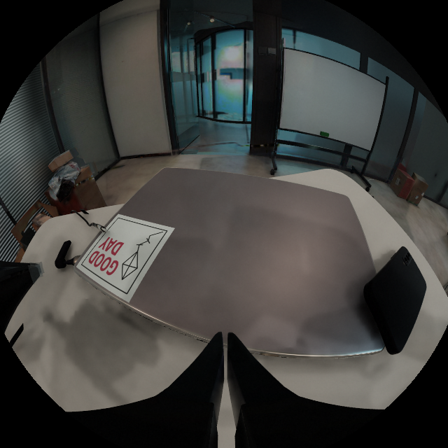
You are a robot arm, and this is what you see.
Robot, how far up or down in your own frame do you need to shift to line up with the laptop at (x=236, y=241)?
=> 36mm up
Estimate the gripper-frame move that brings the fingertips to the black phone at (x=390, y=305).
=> 147mm right; 16mm down; 16mm forward
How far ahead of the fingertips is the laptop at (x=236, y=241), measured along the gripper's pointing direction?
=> 95mm
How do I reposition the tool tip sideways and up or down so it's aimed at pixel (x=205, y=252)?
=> 17mm left; 28mm up
